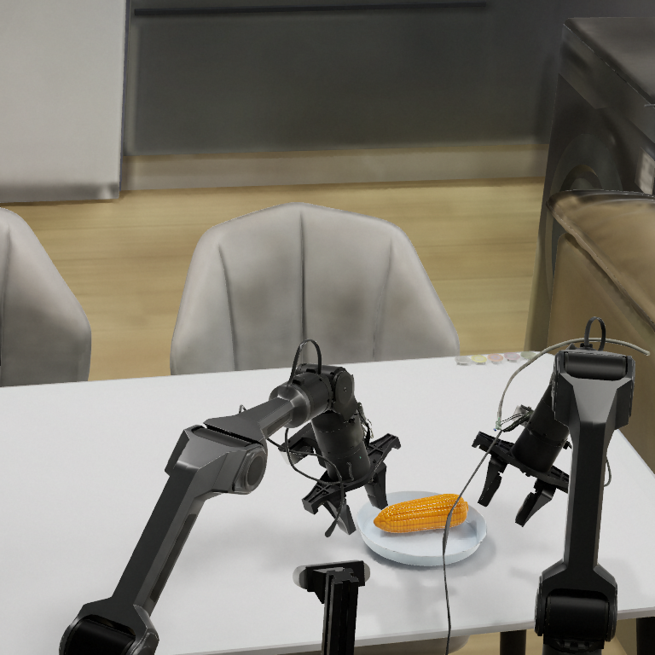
> From where this photo was taken, how far away is the orange corn located at column 429, row 513, in m? A rough figure will do.
3.5 m.
> Which is the far one, the spot at pixel column 254, row 236 or the spot at pixel column 551, row 610?
The spot at pixel column 254, row 236.
> How far back from the lens is the spot at pixel column 365, row 296, in m? A rough figure will do.
4.2 m.
> What distance is the spot at pixel column 589, row 442 from the camera at, in m? A rough figure will do.
3.1 m.
> From the camera, how far is the spot at pixel column 315, row 324, in m? A rough figure will do.
4.2 m.
> Depth of the spot at pixel column 381, row 328 from the viewer, in m? A rough figure will do.
4.2 m.
> How far does the camera sit from the spot at pixel column 624, row 397, in m? A rough figure will do.
3.1 m.
